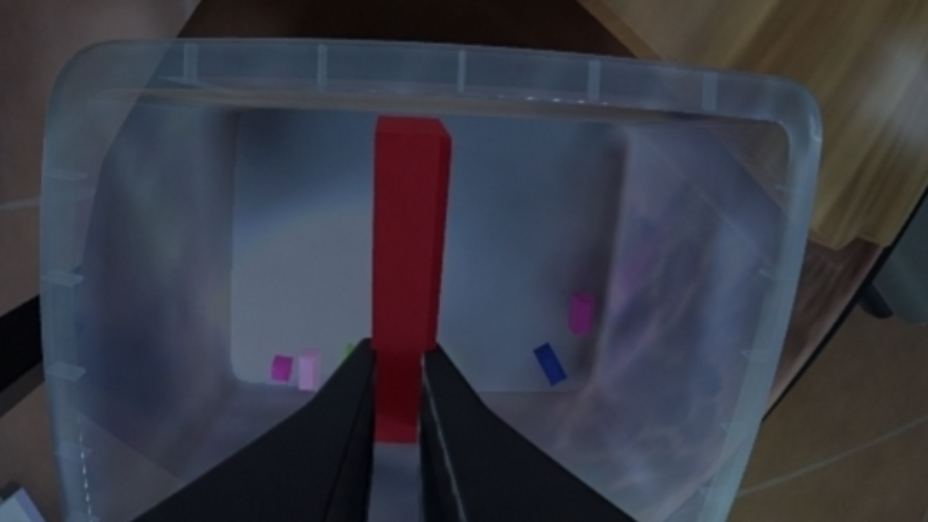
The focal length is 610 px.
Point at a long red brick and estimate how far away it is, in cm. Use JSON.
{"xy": [421, 244], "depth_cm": 9.5}
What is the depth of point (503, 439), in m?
0.069
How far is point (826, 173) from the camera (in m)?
0.237
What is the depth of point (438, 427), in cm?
7.4
